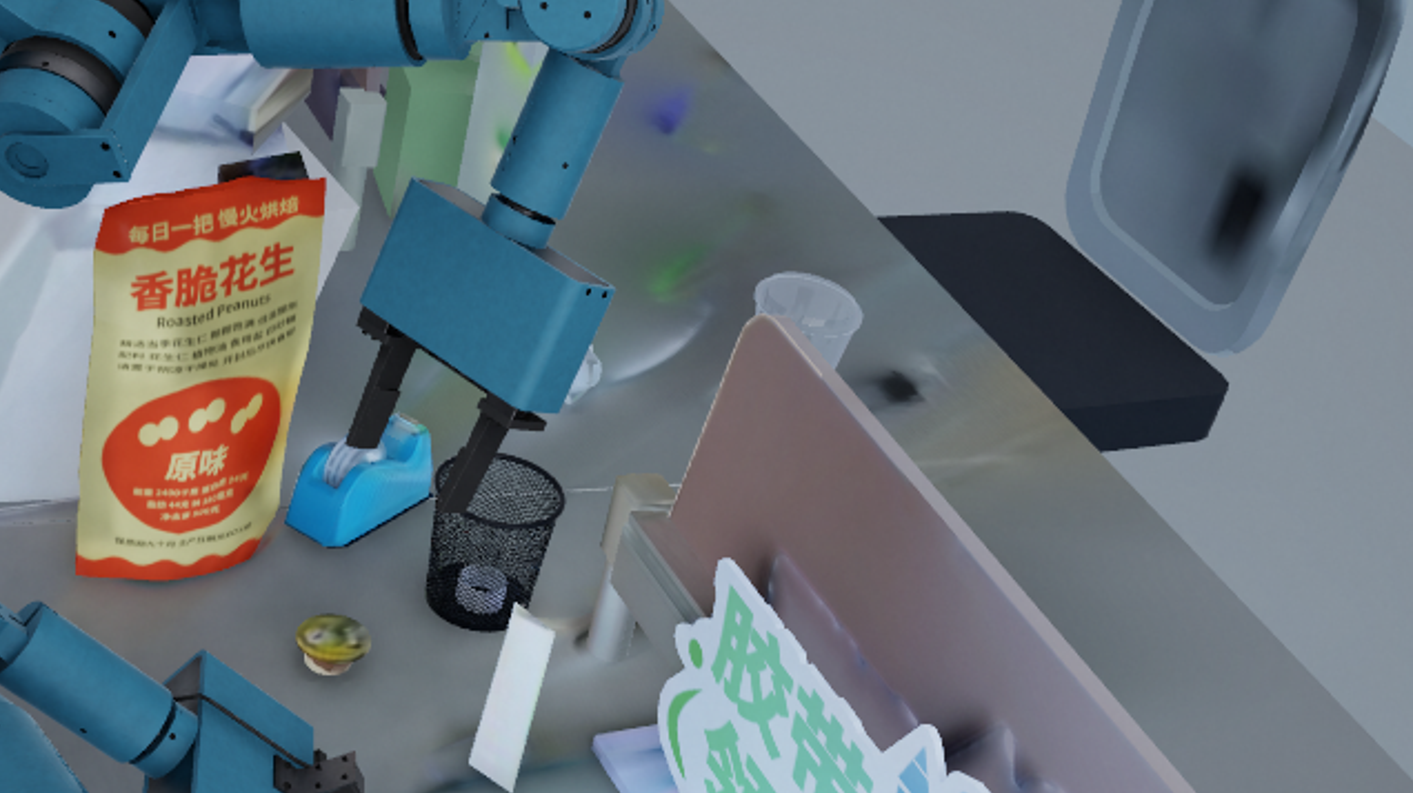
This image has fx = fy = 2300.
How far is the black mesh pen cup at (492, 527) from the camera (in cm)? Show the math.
True size ~ 12.6 cm
Opposite edges: (456, 626), (518, 457)
Size in pixels = sqrt((518 - 456)**2 + (626 - 457)**2) = 180 px
Depth = focal length * true size / size in pixels = 2300 * 12.6 / 180 = 161.0 cm
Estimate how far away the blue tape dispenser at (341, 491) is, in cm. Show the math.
True size ~ 12.5 cm
Opposite edges: (286, 524), (430, 441)
Size in pixels = sqrt((430 - 286)**2 + (524 - 441)**2) = 166 px
Depth = focal length * true size / size in pixels = 2300 * 12.5 / 166 = 173.2 cm
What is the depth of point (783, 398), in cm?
137.5
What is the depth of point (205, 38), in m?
1.337
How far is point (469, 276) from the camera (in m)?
1.353
